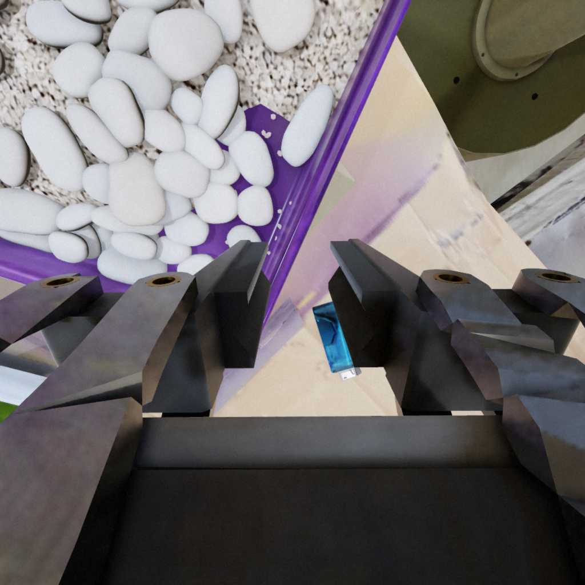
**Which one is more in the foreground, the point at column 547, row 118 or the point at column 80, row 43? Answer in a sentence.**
The nearer one is the point at column 80, row 43.

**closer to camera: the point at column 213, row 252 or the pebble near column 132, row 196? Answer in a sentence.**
It looks like the pebble near column 132, row 196 is nearer.

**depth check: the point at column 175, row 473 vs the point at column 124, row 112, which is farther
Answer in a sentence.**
My answer is the point at column 124, row 112.

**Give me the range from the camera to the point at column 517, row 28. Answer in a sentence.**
It's 45.3 centimeters away.

